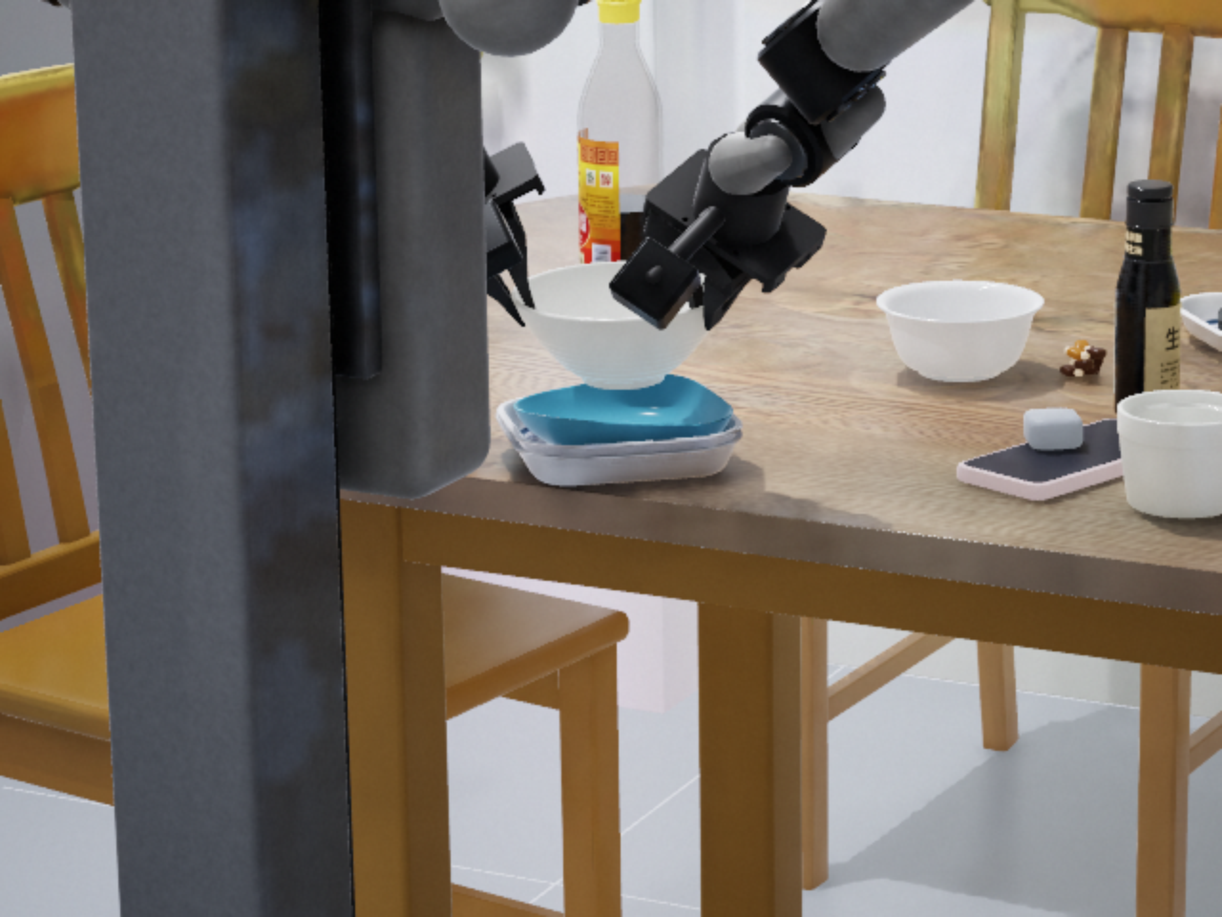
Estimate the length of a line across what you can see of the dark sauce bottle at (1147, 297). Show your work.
True span: about 4.3 cm
Opposite edges: (1115, 296), (1179, 298)
Apparent span = sqrt((1179 - 1115)^2 + (298 - 296)^2) = 64 px
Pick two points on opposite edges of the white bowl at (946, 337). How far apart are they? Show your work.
True span: about 9.8 cm
Opposite edges: (889, 331), (1029, 331)
Apparent span = 1029 - 889 = 140 px
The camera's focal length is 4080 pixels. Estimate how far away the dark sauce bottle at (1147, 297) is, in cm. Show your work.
Depth = focal length * true span / apparent span = 4080 * 4.3 / 64 = 274.1 cm
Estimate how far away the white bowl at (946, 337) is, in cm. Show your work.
Depth = focal length * true span / apparent span = 4080 * 9.8 / 140 = 285.6 cm
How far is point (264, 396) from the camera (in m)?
2.259
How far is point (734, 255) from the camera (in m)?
2.551
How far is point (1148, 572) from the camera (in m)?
2.465
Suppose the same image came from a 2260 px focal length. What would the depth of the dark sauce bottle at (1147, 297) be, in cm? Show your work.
Depth = focal length * true span / apparent span = 2260 * 4.3 / 64 = 151.8 cm
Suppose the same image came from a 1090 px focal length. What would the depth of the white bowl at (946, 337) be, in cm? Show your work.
Depth = focal length * true span / apparent span = 1090 * 9.8 / 140 = 76.3 cm
